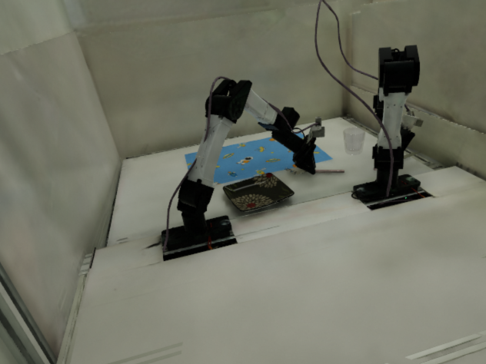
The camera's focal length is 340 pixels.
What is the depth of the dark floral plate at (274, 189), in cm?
115.3
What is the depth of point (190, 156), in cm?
154.6
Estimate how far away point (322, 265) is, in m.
0.829
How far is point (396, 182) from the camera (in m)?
1.050
